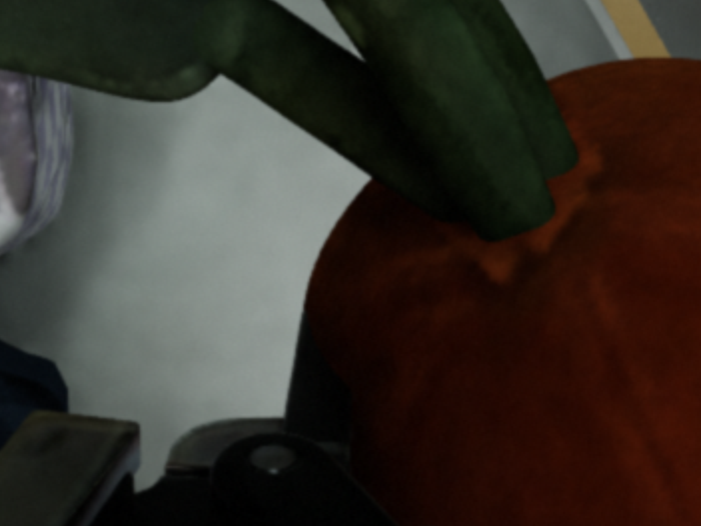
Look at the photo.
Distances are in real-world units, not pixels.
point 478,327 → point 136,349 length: 285 mm.
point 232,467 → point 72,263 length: 292 mm.
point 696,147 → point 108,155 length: 286 mm.
